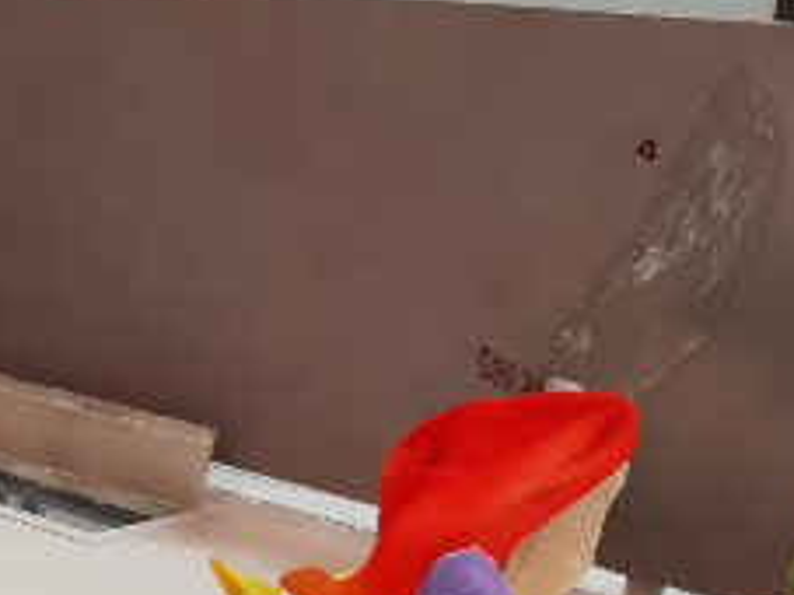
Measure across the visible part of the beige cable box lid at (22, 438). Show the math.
Physical size: about 6.7 cm
Opposite edges: (13, 475), (37, 385)
Size in the image = sqrt((37 - 13)^2 + (475 - 385)^2) = 93 px
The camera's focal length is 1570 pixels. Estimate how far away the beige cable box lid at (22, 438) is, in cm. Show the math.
Depth = focal length * physical size / size in the image = 1570 * 6.7 / 93 = 113.1 cm
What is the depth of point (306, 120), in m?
1.01
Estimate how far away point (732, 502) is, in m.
0.88
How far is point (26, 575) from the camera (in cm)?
88.1
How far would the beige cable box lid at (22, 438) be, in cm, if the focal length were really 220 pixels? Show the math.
Depth = focal length * physical size / size in the image = 220 * 6.7 / 93 = 15.8 cm
